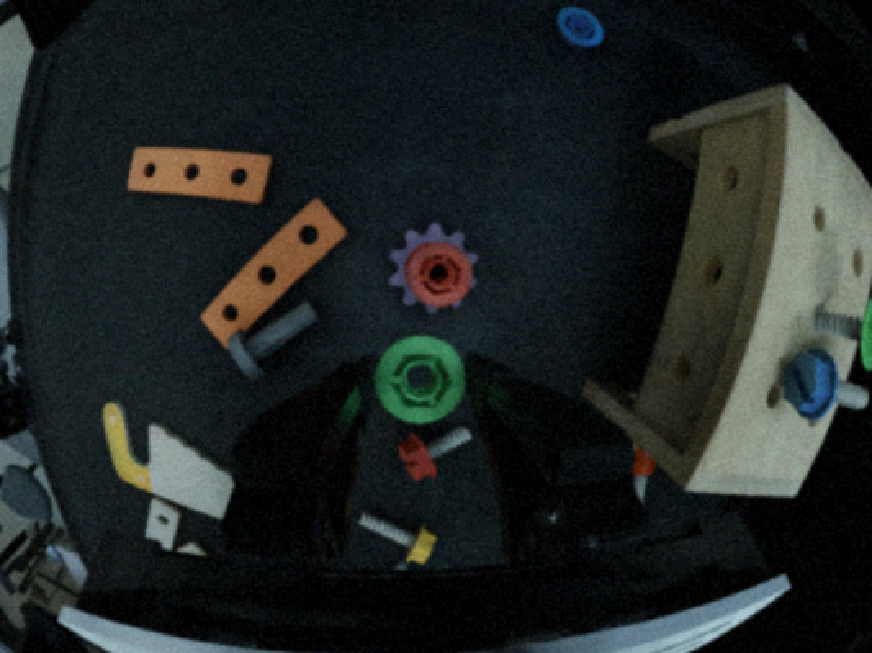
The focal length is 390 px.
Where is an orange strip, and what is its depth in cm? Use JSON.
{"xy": [300, 259], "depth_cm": 22.1}
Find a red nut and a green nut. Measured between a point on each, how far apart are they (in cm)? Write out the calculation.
Red nut: pixel (462, 280), depth ≈ 20.2 cm
Green nut: pixel (452, 380), depth ≈ 14.6 cm
Gap in the image plane ≈ 5.3 cm
Depth gap = 20.2 - 14.6 = 5.6 cm
Straight-line distance = sqrt(gap in the image plane^2 + depth gap^2) = sqrt(5.3^2 + 5.6^2) = 7.7 cm
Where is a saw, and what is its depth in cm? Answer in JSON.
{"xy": [192, 473], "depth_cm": 26.5}
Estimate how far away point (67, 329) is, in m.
0.227
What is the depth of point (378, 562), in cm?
30.8
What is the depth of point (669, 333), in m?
0.185
